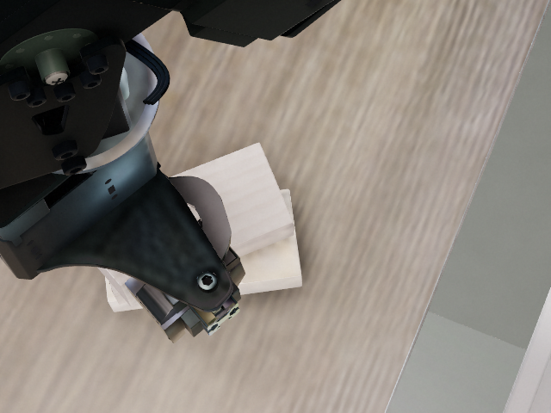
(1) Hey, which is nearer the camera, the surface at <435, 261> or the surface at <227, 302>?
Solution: surface at <227, 302>
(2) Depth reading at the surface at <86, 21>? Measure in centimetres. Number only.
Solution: 32.6
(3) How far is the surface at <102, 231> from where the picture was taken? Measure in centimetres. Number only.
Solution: 43.5
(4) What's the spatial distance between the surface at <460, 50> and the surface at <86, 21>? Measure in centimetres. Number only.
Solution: 26.5
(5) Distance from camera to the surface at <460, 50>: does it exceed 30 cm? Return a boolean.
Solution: true
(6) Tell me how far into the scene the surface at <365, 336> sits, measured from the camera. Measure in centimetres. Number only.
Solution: 54.5
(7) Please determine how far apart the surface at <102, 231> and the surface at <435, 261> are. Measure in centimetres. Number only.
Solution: 15.1
